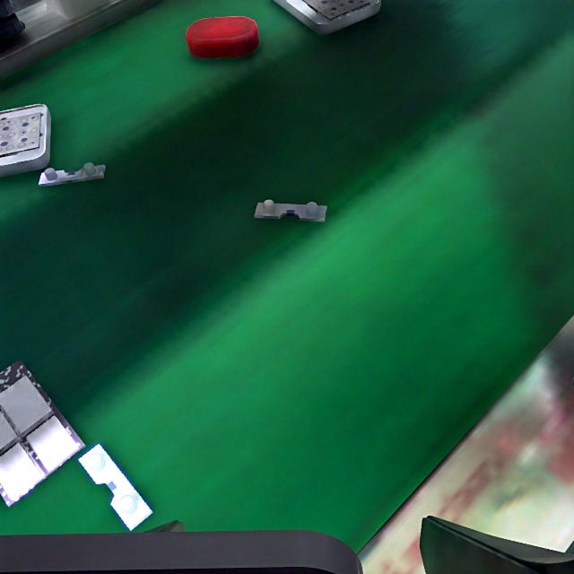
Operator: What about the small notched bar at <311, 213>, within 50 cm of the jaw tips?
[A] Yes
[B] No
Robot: A
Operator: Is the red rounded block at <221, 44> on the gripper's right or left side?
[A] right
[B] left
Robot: B
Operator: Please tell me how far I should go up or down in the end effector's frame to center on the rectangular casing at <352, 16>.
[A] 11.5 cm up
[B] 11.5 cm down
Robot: A
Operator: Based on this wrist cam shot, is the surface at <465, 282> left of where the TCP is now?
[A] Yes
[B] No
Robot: B
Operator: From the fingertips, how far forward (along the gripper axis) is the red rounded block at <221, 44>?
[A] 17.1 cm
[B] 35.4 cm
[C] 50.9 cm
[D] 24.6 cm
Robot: B
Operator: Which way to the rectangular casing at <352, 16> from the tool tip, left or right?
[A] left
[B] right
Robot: B
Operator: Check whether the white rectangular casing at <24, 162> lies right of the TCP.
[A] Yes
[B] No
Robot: B
